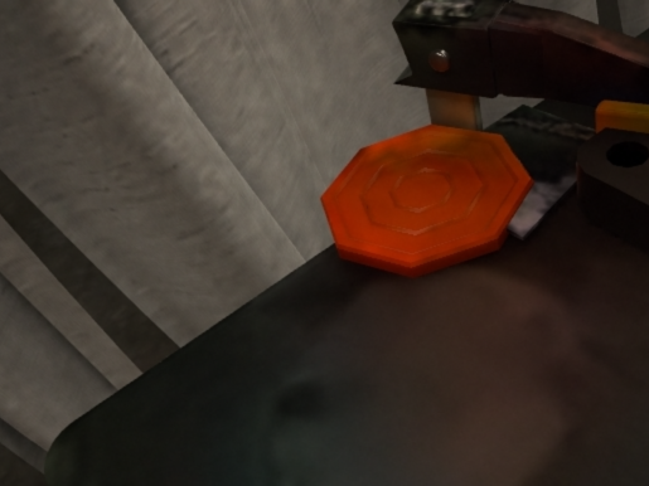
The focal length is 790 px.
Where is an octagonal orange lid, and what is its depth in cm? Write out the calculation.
Pixel: (395, 226)
Opposite edges: (331, 231), (524, 167)
Span in pixels = √((524 - 331)² + (231 - 167)²) = 203 px
True span ≈ 6.3 cm
Depth = focal length · true span / span in pixels = 790 · 6.3 / 203 = 24.5 cm
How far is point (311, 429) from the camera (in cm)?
20.8
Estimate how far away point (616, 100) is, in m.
0.229
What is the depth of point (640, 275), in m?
0.213
